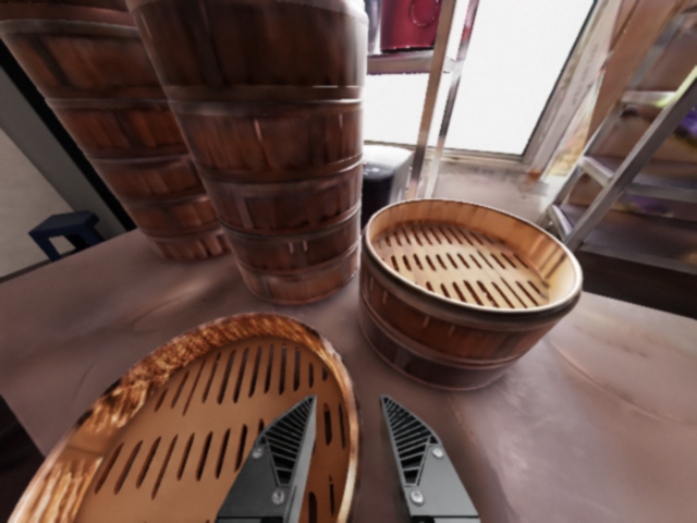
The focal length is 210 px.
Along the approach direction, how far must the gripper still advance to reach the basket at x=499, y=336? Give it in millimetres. approx. 16 mm
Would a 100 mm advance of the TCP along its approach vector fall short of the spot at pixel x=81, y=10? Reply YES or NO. NO
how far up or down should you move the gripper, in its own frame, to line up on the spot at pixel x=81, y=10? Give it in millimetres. up 351 mm
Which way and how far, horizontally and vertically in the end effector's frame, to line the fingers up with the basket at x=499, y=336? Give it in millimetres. right 110 mm; up 45 mm
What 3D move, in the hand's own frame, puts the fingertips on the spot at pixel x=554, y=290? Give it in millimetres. right 196 mm; up 75 mm; forward 60 mm
